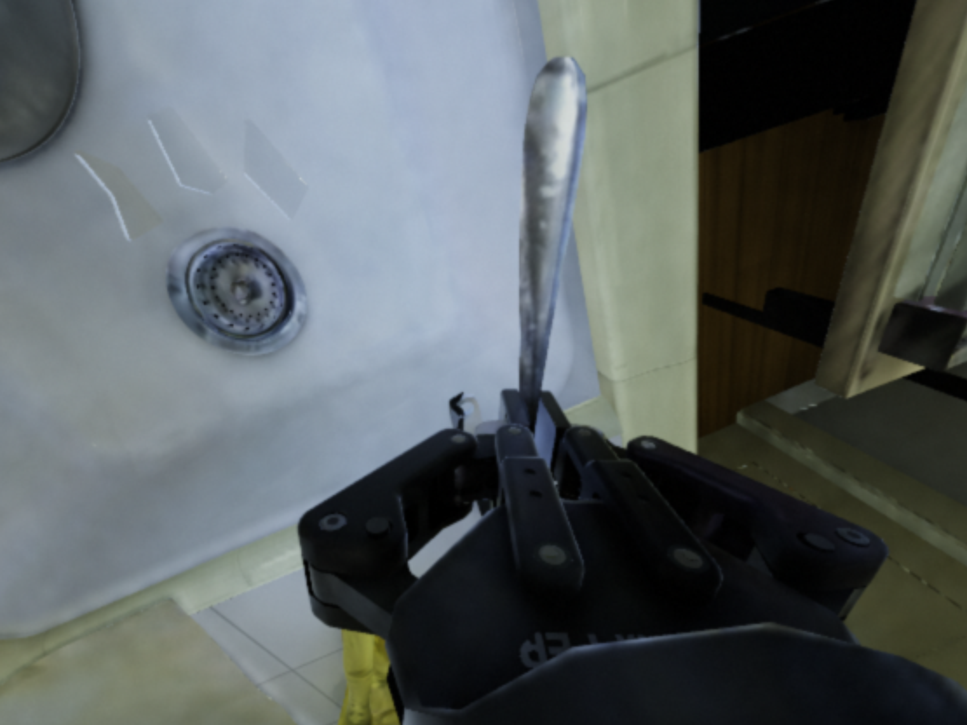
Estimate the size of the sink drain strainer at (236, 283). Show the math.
Actual span ≈ 8.7 cm
Edges: (236, 239), (236, 337)
Span in pixels = 337 - 239 = 98 px
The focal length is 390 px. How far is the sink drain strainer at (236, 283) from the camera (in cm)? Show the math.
Depth = focal length × actual span / span in pixels = 390 × 8.7 / 98 = 34.6 cm
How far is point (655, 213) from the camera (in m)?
0.20
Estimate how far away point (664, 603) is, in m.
0.07
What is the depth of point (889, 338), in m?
0.28
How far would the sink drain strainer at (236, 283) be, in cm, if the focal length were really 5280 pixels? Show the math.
Depth = focal length × actual span / span in pixels = 5280 × 8.7 / 98 = 468.7 cm
